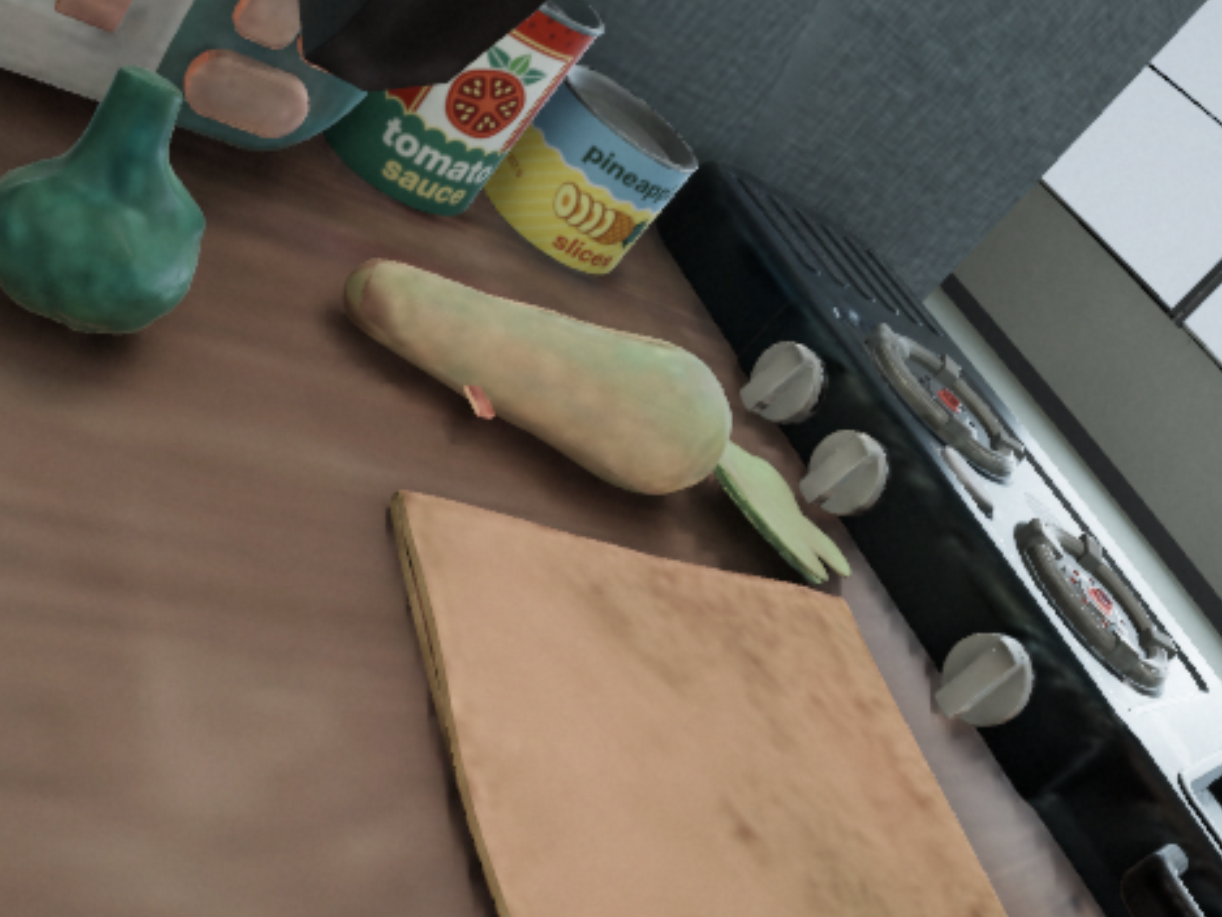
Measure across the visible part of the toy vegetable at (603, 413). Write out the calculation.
Physical span ≈ 4.0 cm
Edge pixels: (578, 465), (642, 336)
Apparent span = √((642 − 578)² + (465 − 336)²) = 144 px
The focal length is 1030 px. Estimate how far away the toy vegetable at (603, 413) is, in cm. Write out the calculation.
Depth = focal length × physical span ÷ apparent span = 1030 × 4.0 ÷ 144 = 28.6 cm
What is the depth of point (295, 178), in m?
0.29
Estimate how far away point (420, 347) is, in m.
0.26
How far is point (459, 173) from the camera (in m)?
0.34
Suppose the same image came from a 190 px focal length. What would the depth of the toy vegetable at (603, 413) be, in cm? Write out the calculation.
Depth = focal length × physical span ÷ apparent span = 190 × 4.0 ÷ 144 = 5.3 cm
